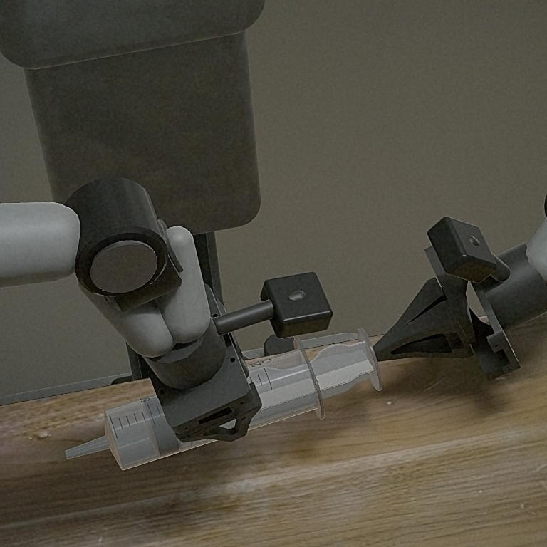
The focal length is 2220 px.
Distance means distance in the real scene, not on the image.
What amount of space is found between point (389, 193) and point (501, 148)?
0.547 feet

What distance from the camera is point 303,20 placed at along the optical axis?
3.115m

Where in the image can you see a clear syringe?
(339, 365)

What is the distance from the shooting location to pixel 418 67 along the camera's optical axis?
3.059m

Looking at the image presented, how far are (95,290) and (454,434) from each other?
1.263 feet

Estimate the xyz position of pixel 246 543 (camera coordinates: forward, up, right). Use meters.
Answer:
(1.709, -0.208, -0.021)

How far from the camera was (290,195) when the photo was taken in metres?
2.951

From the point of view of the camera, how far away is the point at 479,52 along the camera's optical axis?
3068 mm

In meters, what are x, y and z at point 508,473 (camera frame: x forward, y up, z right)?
(1.732, -0.156, 0.183)

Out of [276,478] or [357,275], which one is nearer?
[276,478]

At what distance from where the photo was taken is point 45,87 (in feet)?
5.432

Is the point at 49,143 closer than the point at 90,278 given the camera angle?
No

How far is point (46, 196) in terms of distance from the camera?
2968 millimetres

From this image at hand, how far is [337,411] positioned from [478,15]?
1436 mm

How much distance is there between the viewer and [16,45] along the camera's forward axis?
1567 millimetres

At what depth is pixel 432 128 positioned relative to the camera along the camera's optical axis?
9.843ft

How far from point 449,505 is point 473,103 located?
1.372 m

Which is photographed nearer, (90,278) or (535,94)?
(90,278)
